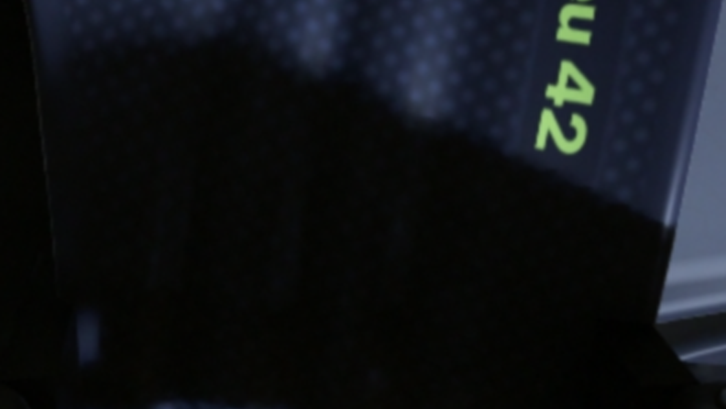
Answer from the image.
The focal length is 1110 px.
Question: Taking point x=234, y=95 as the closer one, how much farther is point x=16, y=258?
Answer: 39 mm.

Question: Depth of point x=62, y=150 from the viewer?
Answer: 117 mm.

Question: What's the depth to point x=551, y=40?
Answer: 123 mm.

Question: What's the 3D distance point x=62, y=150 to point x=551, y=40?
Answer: 54 mm.

